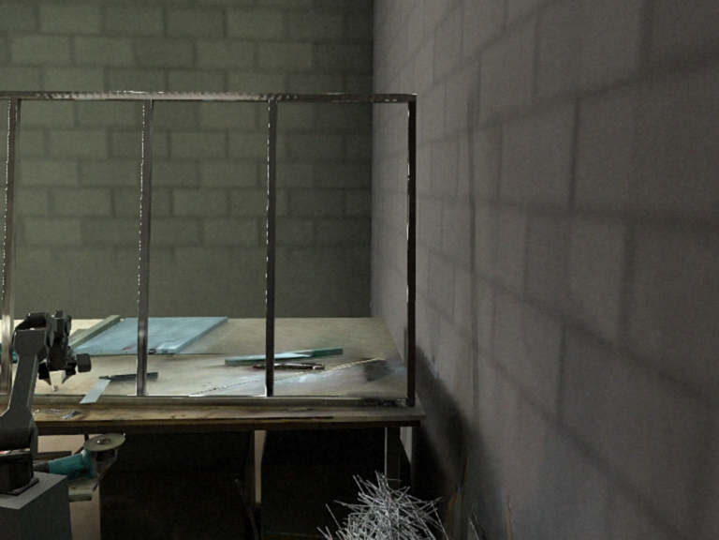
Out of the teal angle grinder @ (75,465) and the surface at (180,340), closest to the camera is the teal angle grinder @ (75,465).
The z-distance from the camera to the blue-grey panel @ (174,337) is two hundred forty centimetres.
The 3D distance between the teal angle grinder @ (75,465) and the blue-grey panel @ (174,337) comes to ninety-three centimetres.
